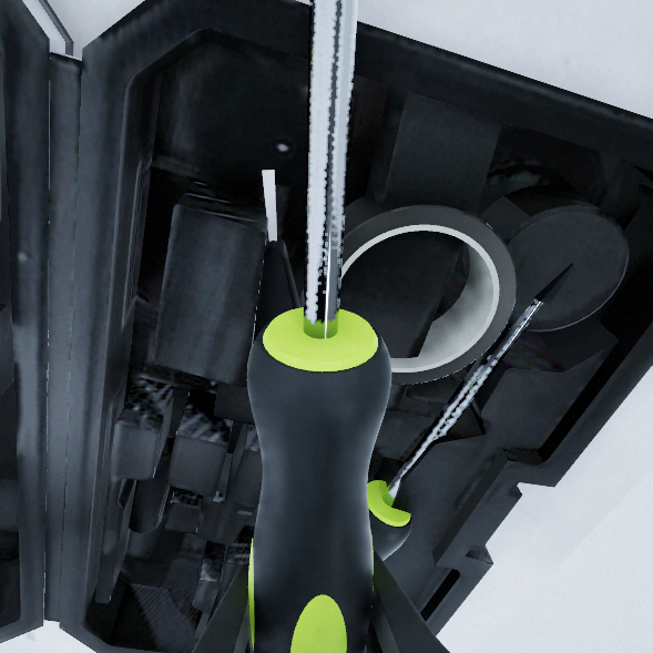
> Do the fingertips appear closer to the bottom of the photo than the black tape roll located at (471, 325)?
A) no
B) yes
B
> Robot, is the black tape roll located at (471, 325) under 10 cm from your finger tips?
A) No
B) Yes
B
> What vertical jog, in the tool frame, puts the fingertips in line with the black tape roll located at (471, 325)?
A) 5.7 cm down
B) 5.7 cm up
B
